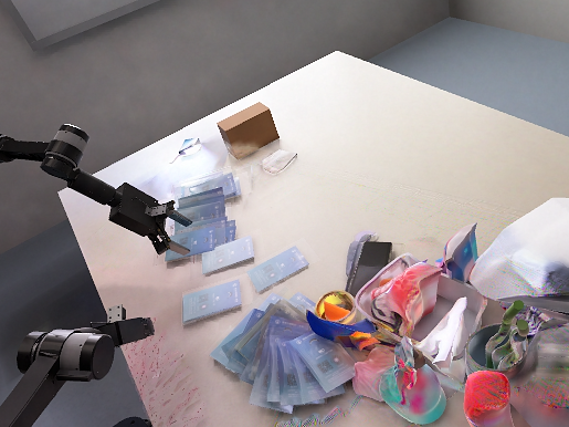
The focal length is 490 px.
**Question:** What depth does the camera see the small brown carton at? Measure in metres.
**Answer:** 1.52 meters

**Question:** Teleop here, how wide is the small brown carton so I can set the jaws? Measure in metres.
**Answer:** 0.17 meters

